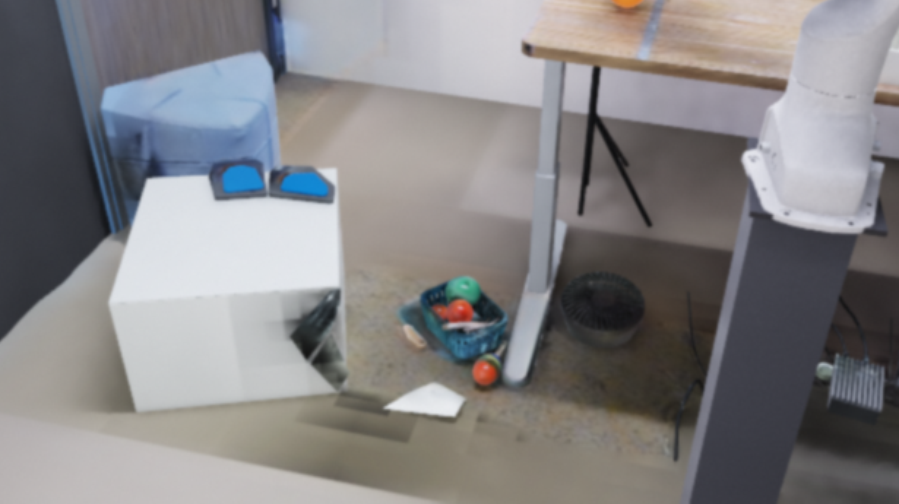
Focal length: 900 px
1. Judging by the image, how wide do you think the white box located at (190, 338) is in metres? Roughly is fine.
I'd put it at 0.5 m.
2. What is the depth value of the basket located at (486, 330) in metres? Roughly is fine.
Looks like 2.1 m.
3. dist the basket located at (486, 330) to the white box located at (190, 338) in metres? Roughly is fine.
About 0.6 m.
4. Give me the depth of the white box located at (190, 338). Give it in metres. Roughly is fine.
Depth: 1.9 m.
